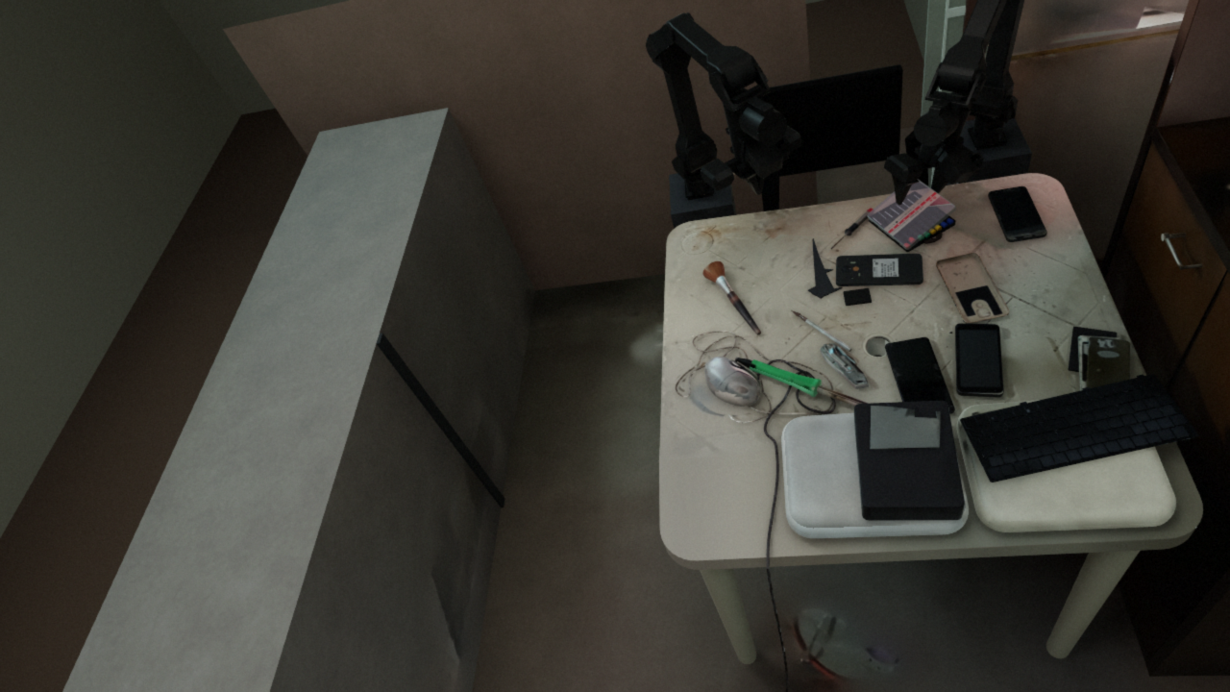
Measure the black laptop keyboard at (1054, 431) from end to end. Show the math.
True span ≈ 29.9 cm
Opposite edges: (974, 449), (1176, 404)
Span in the image = √((1176 − 974)² + (449 − 404)²) = 207 px
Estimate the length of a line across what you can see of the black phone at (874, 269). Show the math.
True span ≈ 15.8 cm
Opposite edges: (836, 270), (922, 269)
Span in the image = √((922 − 836)² + (270 − 269)²) = 86 px
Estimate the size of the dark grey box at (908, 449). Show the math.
True span ≈ 18.9 cm
Opposite edges: (904, 401), (914, 519)
Span in the image = √((914 − 904)² + (519 − 401)²) = 118 px
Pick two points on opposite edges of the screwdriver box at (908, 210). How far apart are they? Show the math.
True span ≈ 13.8 cm
Opposite edges: (891, 193), (938, 240)
Span in the image = √((938 − 891)² + (240 − 193)²) = 66 px
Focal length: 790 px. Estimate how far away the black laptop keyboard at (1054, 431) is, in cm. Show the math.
Distance = focal length × true span / span in the image = 790 × 29.9 / 207 = 114.1 cm
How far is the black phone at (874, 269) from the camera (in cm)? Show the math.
Distance = focal length × true span / span in the image = 790 × 15.8 / 86 = 145.1 cm
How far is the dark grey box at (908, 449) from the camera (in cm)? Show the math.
Distance = focal length × true span / span in the image = 790 × 18.9 / 118 = 126.5 cm
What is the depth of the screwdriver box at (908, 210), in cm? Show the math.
Distance = focal length × true span / span in the image = 790 × 13.8 / 66 = 165.2 cm
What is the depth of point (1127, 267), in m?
1.518
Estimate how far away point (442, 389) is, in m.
1.959
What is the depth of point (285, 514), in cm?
145.0
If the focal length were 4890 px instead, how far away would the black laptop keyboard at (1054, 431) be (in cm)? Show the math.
Distance = focal length × true span / span in the image = 4890 × 29.9 / 207 = 706.3 cm
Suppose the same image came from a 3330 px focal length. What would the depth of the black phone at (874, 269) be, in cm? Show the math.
Distance = focal length × true span / span in the image = 3330 × 15.8 / 86 = 611.8 cm
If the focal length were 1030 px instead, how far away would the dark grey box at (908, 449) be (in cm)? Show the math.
Distance = focal length × true span / span in the image = 1030 × 18.9 / 118 = 165.0 cm
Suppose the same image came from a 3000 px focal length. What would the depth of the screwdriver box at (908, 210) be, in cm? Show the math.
Distance = focal length × true span / span in the image = 3000 × 13.8 / 66 = 627.3 cm
